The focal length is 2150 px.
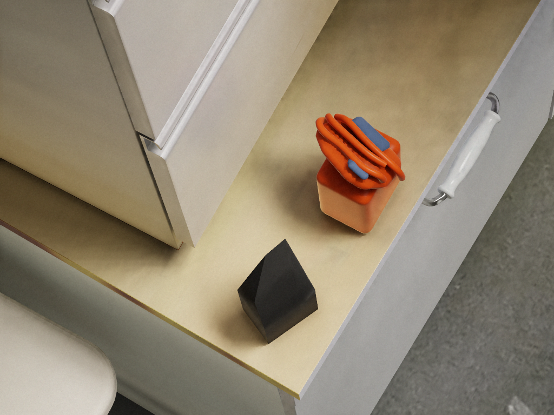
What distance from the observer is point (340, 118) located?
6.384 feet

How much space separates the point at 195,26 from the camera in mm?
1675

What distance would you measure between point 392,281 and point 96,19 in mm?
921

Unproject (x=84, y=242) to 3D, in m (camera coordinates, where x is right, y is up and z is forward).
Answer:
(-0.186, -0.034, 2.074)

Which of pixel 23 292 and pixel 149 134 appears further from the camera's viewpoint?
pixel 23 292

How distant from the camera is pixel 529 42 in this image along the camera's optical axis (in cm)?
236.6

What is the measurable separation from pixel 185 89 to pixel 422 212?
24.07 inches

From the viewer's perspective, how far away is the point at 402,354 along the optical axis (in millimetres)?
2784

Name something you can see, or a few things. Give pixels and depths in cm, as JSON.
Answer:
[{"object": "white-handled drawer", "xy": [452, 179], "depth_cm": 215.4}, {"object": "black angular block", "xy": [269, 297], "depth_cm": 194.5}]

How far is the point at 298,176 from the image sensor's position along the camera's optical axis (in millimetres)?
2080

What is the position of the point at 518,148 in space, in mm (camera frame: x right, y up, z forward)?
(310, 76, 2765)

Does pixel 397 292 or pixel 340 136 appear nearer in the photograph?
pixel 340 136

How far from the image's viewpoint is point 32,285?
2474 millimetres

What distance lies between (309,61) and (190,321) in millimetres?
286

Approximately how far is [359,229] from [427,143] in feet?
0.37

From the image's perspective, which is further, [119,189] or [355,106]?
[355,106]

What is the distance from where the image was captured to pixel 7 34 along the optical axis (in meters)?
1.66

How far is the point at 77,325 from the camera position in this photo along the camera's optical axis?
2569 mm
